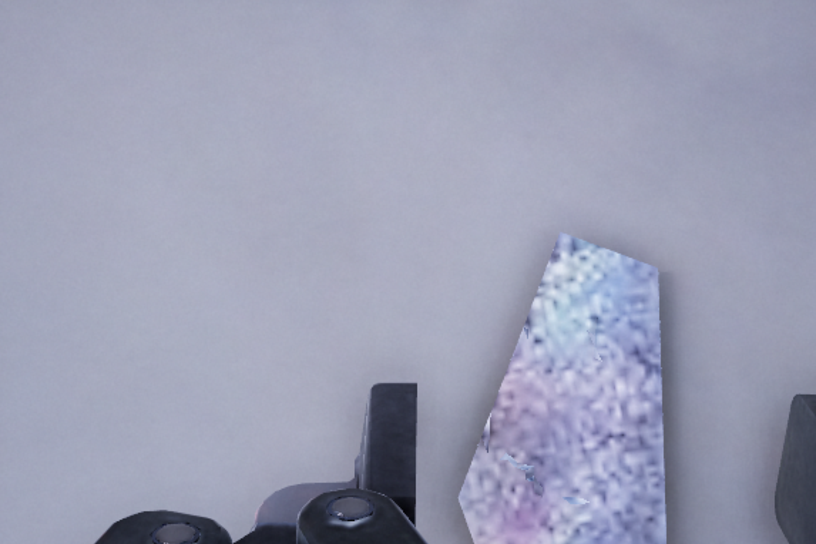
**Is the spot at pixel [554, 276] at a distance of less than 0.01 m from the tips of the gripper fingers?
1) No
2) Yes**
1)

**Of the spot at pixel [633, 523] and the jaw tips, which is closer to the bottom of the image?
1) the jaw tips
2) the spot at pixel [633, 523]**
2)

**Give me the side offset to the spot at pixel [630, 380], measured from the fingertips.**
right 0.007 m

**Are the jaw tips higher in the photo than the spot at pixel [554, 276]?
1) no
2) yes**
1)

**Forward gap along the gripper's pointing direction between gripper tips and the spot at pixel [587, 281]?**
0.019 m

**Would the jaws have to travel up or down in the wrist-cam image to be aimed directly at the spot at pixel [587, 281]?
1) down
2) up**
2)

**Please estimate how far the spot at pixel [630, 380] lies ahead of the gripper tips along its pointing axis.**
0.009 m

